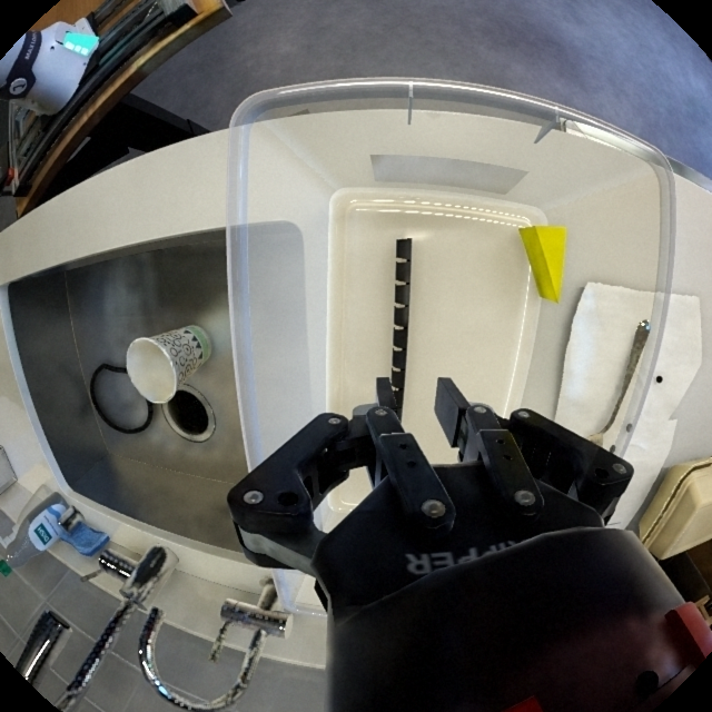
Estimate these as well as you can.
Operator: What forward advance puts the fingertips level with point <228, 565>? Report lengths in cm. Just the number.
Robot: 10
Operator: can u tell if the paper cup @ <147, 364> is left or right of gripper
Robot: left
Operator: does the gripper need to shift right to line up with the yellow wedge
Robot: yes
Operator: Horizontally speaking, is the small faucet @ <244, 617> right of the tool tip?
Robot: no
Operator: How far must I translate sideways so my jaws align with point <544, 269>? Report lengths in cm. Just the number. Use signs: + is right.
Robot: 9
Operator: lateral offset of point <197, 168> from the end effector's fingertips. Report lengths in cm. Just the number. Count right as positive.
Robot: -16
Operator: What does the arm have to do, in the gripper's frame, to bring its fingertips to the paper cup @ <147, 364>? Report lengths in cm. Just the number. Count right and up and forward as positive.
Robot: (-32, -6, 20)
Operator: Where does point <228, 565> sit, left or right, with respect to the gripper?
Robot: left
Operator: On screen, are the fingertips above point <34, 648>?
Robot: yes
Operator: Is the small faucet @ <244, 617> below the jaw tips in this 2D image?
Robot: yes
